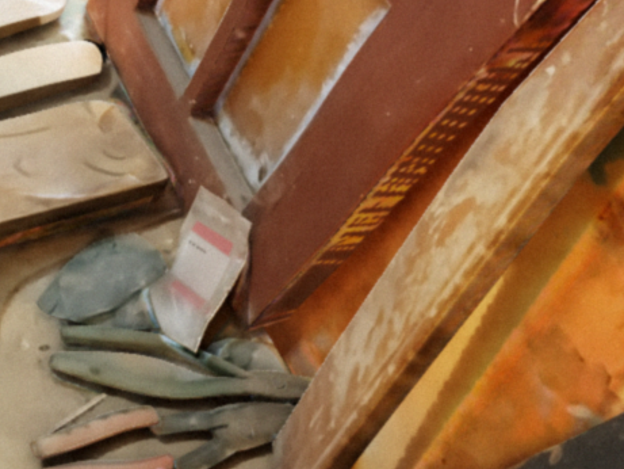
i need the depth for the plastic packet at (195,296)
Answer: About 78.3 cm.
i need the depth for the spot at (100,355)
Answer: About 75.0 cm.
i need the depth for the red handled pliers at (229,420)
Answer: About 75.9 cm.
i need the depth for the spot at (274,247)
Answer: About 75.0 cm.
